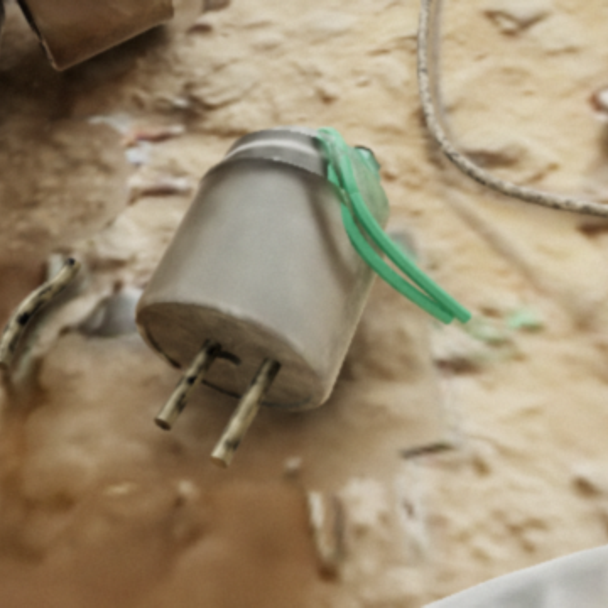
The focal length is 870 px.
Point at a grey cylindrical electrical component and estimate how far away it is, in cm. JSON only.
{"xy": [244, 242], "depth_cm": 23.0}
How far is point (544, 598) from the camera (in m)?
0.121
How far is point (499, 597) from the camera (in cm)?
12.6
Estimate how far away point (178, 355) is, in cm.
26.0
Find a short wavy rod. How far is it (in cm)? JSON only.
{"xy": [58, 286], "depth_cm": 30.1}
